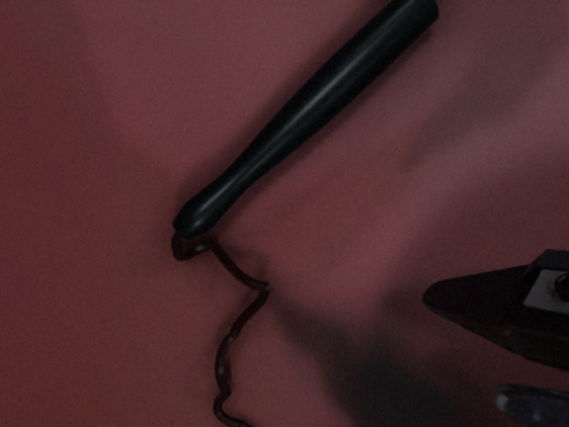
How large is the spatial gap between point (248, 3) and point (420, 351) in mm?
187

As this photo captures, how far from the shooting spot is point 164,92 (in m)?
0.225

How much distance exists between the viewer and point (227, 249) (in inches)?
9.51

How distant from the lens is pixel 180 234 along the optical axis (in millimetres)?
215

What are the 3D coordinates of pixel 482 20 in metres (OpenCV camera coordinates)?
(0.090, -0.088, 0.225)

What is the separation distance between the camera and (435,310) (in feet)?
0.414

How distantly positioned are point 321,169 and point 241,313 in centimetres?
7.7

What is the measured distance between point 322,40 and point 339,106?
0.035 metres

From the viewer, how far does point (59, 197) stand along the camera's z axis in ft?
0.761

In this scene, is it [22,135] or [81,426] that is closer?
[22,135]

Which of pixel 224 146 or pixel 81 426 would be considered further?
pixel 81 426

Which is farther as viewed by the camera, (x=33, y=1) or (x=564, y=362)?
(x=33, y=1)

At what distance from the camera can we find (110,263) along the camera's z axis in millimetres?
240

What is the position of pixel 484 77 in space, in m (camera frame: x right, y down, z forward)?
(0.093, -0.063, 0.231)

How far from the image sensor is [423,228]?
0.245 metres

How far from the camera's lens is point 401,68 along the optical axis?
228mm

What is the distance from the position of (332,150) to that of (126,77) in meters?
0.095

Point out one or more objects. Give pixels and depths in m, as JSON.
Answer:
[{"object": "black handle", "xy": [340, 70], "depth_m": 0.205}, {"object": "dark brown jump rope", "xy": [250, 282], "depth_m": 0.227}]
